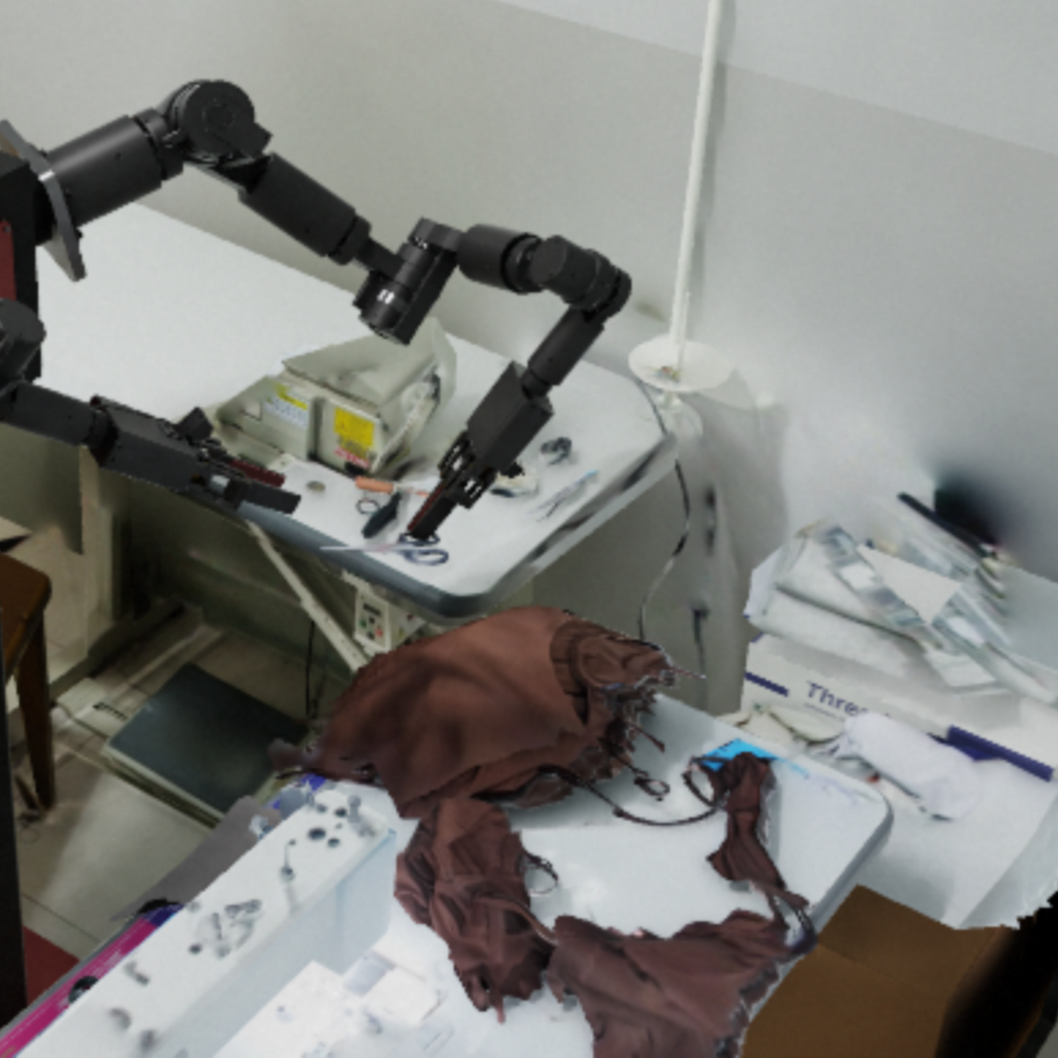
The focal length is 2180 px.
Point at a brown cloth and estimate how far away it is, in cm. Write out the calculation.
Location: (487, 665)
Edges: (276, 770), (551, 667)
Apparent size = sqrt((551 - 276)**2 + (770 - 667)**2) = 294 px
Real size ~ 31.4 cm
Depth = focal length * real size / apparent size = 2180 * 31.4 / 294 = 232.8 cm
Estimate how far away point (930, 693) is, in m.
2.631
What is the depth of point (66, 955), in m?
3.070
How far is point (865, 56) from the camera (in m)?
2.630
